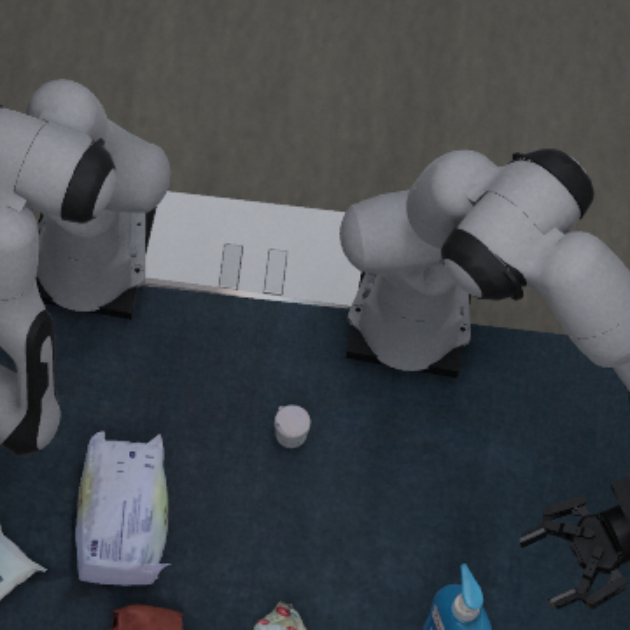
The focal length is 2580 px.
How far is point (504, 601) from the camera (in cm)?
373.7
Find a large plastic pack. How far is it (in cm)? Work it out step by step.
Pixel: (128, 504)
Edge pixels: (119, 441), (123, 586)
Apparent size = √((123 - 119)² + (586 - 441)²) = 145 px
Actual size ≈ 20.7 cm
Depth = focal length × actual size / apparent size = 2580 × 20.7 / 145 = 368.3 cm
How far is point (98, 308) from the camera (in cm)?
390.0
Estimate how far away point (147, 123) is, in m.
4.914
